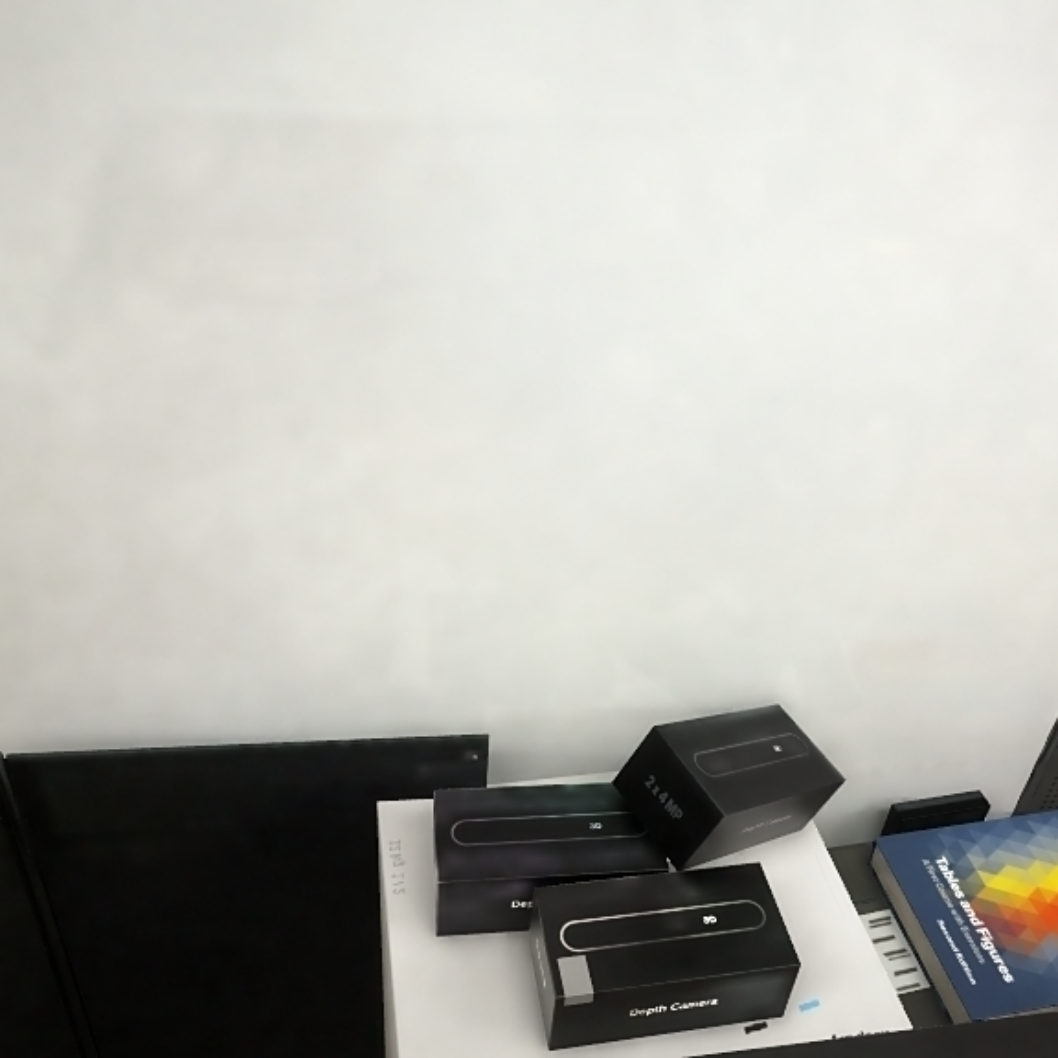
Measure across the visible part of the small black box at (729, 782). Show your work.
Real size ≈ 12.5 cm
Edges: (706, 716), (751, 846)
Apparent size = √((751 - 706)² + (846 - 716)²) = 138 px
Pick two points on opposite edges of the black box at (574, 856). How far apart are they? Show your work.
Real size ≈ 19.7 cm
Edges: (433, 863), (662, 852)
Apparent size = √((662 - 433)² + (863 - 852)²) = 229 px
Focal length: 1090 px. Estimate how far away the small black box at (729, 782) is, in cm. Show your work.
Distance = focal length × real size / apparent size = 1090 × 12.5 / 138 = 98.7 cm
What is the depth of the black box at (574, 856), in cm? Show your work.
Distance = focal length × real size / apparent size = 1090 × 19.7 / 229 = 93.8 cm
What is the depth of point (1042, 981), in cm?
98.6
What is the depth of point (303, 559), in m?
0.93
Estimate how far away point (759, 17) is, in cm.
72.0
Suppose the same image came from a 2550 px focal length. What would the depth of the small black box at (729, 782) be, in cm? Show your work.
Distance = focal length × real size / apparent size = 2550 × 12.5 / 138 = 231.0 cm
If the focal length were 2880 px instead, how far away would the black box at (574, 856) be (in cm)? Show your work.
Distance = focal length × real size / apparent size = 2880 × 19.7 / 229 = 247.8 cm
